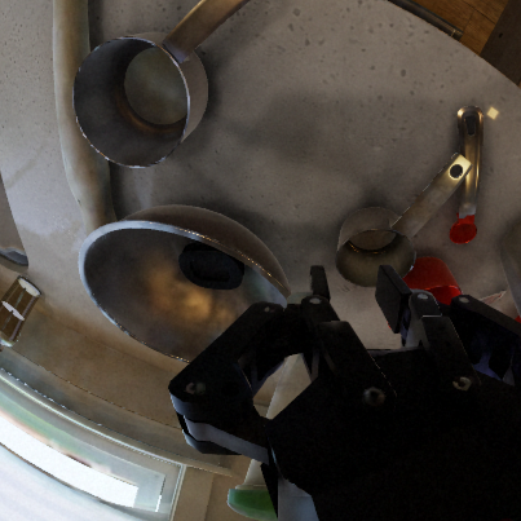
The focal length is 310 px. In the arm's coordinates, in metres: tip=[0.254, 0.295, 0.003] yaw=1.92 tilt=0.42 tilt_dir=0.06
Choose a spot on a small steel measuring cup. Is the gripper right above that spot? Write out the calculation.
Small steel measuring cup: at (366, 239)
Where the gripper would land: (346, 196)
Gap right in the image ~ 0.022 m
Gap up in the image ~ -0.040 m
Image right, in the arm's axes = (cos(yaw), sin(yaw)) = (cos(1.92), sin(1.92)) = (-0.342, 0.940)
Image up, in the arm's axes = (-sin(yaw), cos(yaw)) = (-0.940, -0.342)
Move = gap right * image right + gap up * image up = 0.022 * (-0.342, 0.940) + (-0.040) * (-0.940, -0.342) = (0.030, 0.034) m
Goal = tip + move = (0.254, 0.295) + (0.030, 0.034) = (0.284, 0.329) m
Distance to move = sqrt(0.030**2 + 0.034**2) = 0.045 m
Lined up (within 0.02 m)? 0.045 >= 0.02, so no
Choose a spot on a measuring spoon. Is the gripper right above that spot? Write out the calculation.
Measuring spoon: at (459, 230)
Where the gripper would land: (346, 196)
Gap right in the image ~ 0.100 m
Gap up in the image ~ -0.020 m
Image right, in the arm's axes = (cos(yaw), sin(yaw)) = (cos(1.92), sin(1.92)) = (-0.342, 0.940)
Image up, in the arm's axes = (-sin(yaw), cos(yaw)) = (-0.940, -0.342)
Move = gap right * image right + gap up * image up = 0.100 * (-0.342, 0.940) + (-0.020) * (-0.940, -0.342) = (-0.015, 0.101) m
Goal = tip + move = (0.254, 0.295) + (-0.015, 0.101) = (0.239, 0.396) m
Distance to move = sqrt((-0.015)**2 + 0.101**2) = 0.102 m
Lined up (within 0.02 m)? 0.102 >= 0.02, so no
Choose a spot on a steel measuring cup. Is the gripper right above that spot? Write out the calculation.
Steel measuring cup: at (115, 93)
Where the gripper would land: (346, 196)
Gap right in the image ~ -0.174 m
Gap up in the image ~ 0.087 m
Image right, in the arm's axes = (cos(yaw), sin(yaw)) = (cos(1.92), sin(1.92)) = (-0.342, 0.940)
Image up, in the arm's axes = (-sin(yaw), cos(yaw)) = (-0.940, -0.342)
Move = gap right * image right + gap up * image up = -0.174 * (-0.342, 0.940) + 0.087 * (-0.940, -0.342) = (-0.022, -0.193) m
Goal = tip + move = (0.254, 0.295) + (-0.022, -0.193) = (0.232, 0.102) m
Distance to move = sqrt((-0.022)**2 + (-0.193)**2) = 0.194 m
Lined up (within 0.02 m)? 0.194 >= 0.02, so no
